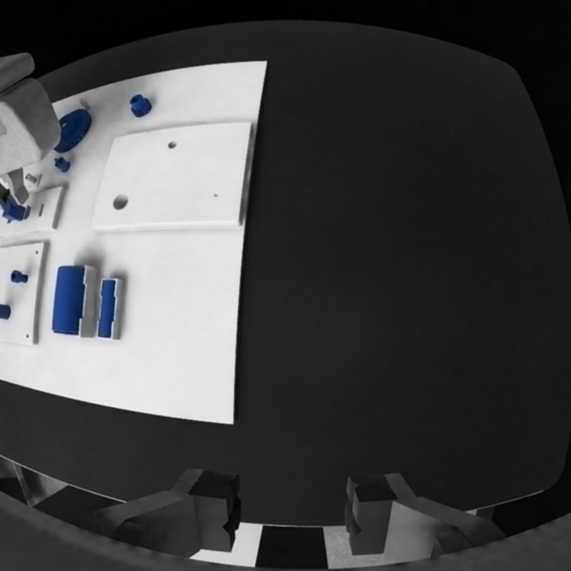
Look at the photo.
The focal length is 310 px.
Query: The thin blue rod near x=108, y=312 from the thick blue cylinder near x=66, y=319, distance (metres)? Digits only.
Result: 0.041
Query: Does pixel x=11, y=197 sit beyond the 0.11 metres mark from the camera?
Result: Yes.
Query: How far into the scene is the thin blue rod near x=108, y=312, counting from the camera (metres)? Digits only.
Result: 0.243
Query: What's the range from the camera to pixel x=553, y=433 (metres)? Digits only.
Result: 0.222
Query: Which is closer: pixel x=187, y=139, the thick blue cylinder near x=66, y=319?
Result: thick blue cylinder near x=66, y=319
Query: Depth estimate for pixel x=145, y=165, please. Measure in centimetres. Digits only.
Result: 26.6
